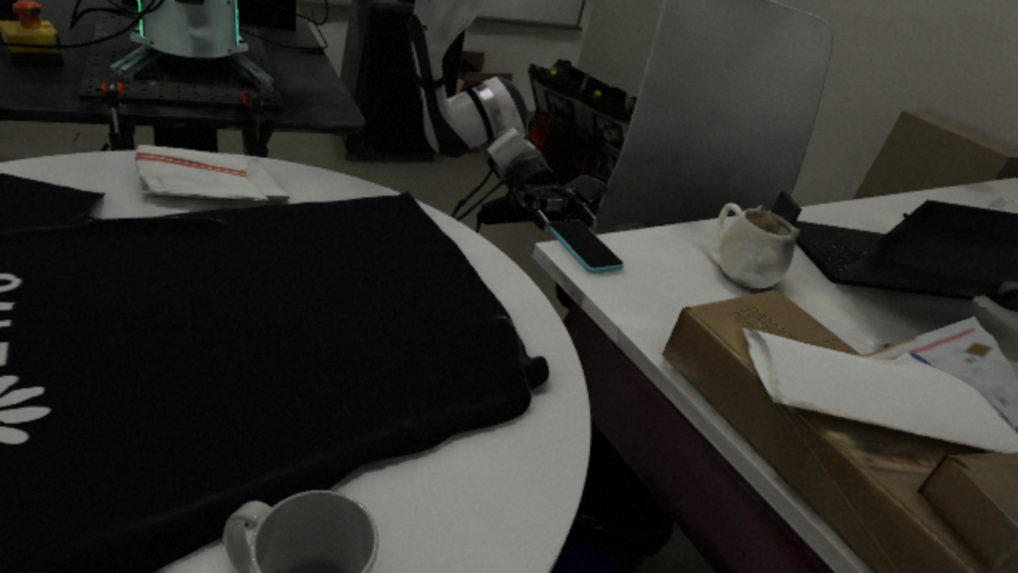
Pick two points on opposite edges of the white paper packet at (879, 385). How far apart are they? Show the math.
Actual size: about 29.0 cm
Edges: (751, 357), (1003, 413)
Size in the image = sqrt((1003 - 751)^2 + (413 - 357)^2) = 258 px
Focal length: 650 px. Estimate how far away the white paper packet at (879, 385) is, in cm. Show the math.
Distance = focal length * actual size / size in the image = 650 * 29.0 / 258 = 73.1 cm
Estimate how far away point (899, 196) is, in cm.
160.1
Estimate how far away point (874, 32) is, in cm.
239.2
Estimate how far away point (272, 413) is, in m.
0.628
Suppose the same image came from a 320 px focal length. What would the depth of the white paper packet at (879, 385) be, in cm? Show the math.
Distance = focal length * actual size / size in the image = 320 * 29.0 / 258 = 36.0 cm
